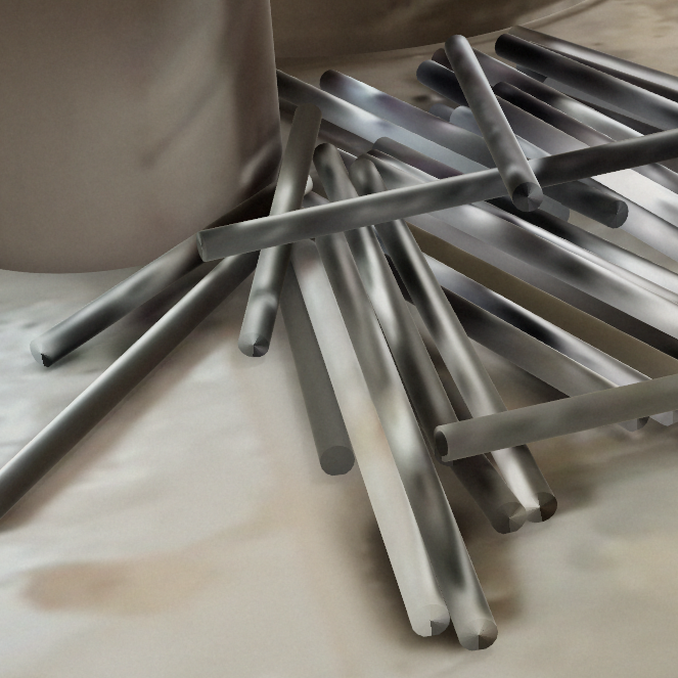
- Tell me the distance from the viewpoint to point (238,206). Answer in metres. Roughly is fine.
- 0.88 meters
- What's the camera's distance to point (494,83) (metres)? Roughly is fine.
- 0.99 meters
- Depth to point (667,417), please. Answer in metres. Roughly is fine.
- 0.74 meters
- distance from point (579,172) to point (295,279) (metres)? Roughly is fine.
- 0.12 meters
